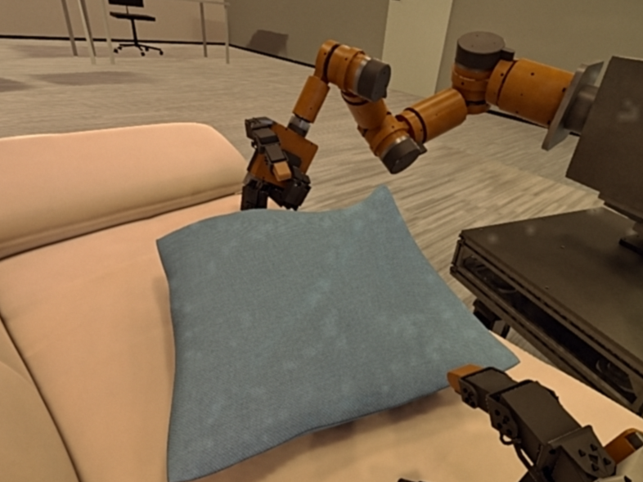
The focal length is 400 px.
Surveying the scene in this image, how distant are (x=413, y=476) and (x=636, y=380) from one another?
0.492 metres

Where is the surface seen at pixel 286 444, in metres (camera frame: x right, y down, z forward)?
(-0.039, 0.236, 0.470)

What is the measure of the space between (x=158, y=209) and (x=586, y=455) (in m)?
0.913

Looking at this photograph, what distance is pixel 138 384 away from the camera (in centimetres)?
55.2

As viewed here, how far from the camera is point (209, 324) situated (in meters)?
0.472

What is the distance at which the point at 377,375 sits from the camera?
1.537 feet

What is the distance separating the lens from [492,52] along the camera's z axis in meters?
0.981

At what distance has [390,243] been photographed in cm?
56.8

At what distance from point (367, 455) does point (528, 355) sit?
0.343 m

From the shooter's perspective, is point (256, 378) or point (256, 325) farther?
point (256, 325)

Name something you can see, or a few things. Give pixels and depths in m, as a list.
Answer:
- blue cushion (266, 371): 0.435 m

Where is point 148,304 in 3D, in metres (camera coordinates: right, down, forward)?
(-0.279, 0.103, 0.682)

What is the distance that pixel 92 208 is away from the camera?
86.9 centimetres

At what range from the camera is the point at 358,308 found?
1.657 feet

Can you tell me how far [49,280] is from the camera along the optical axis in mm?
735

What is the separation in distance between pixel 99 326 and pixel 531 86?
1.025 m

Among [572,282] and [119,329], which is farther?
[572,282]

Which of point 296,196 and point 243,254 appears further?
point 296,196
